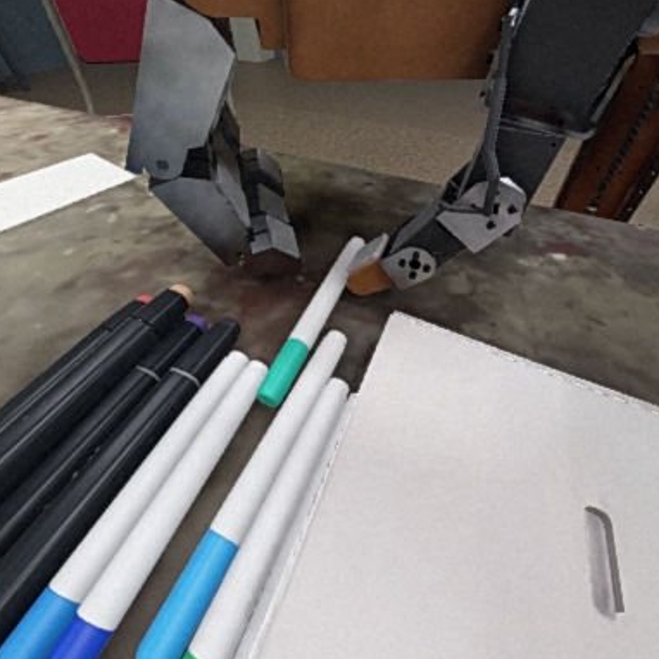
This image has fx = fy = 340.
Operator: Estimate the true distance between the black marker seen at 112,357 and the white marker seen at 307,335.
Robot: 85 millimeters
Operator: Find the distance between the black marker seen at 112,357 and the camera.
Robot: 160 millimeters
Operator: Based on this photo, what's the distance between the point at 492,456 and the point at 40,183?
Robot: 413 millimeters
Operator: From the camera's point of view, which is nearer: the white marker seen at 307,335 or the point at 468,564?
Robot: the point at 468,564
Operator: camera to the point at 492,456 distance pls
Robot: 118 millimeters
Operator: Give me the difference in range between the point at 40,183 and the point at 135,459, the first being farther.
Robot: 160 millimeters
Operator: Measure how far the point at 556,16 and the point at 56,140 are from each other.
Robot: 503 millimeters
Operator: How far are the point at 54,533 and the point at 135,459 from each other?
Robot: 27 millimeters
